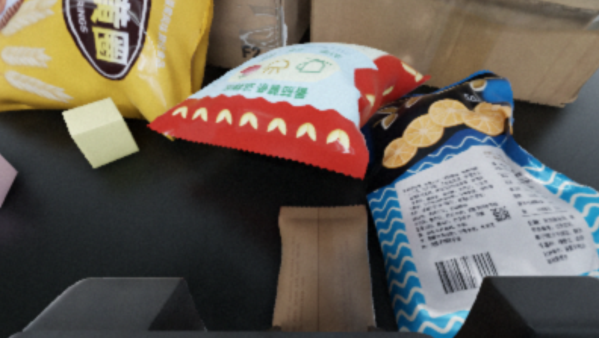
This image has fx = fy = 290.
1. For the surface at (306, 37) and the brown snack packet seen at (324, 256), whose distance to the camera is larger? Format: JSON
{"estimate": "surface at (306, 37)"}
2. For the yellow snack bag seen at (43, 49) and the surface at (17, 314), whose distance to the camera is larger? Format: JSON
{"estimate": "yellow snack bag seen at (43, 49)"}
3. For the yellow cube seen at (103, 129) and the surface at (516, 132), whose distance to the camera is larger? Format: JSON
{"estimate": "surface at (516, 132)"}
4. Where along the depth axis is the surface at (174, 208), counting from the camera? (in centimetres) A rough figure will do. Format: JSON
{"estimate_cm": 21}
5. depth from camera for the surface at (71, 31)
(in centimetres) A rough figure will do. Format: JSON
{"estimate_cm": 22}
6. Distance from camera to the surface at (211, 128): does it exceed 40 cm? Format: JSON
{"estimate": false}
